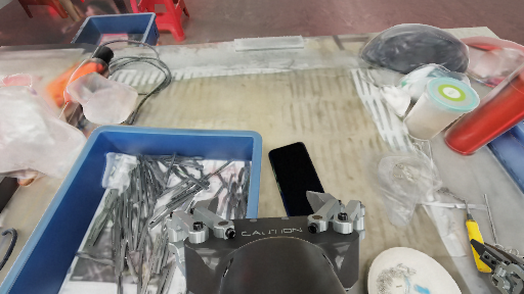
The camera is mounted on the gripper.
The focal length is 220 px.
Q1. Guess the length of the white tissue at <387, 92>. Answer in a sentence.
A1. That's around 7.6 cm.

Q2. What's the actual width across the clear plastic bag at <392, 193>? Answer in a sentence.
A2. I'd say 11.8 cm.

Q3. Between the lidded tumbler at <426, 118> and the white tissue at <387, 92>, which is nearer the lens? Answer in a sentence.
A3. The lidded tumbler is nearer.

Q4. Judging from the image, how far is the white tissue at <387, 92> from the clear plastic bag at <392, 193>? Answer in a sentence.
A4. My estimate is 25.4 cm.

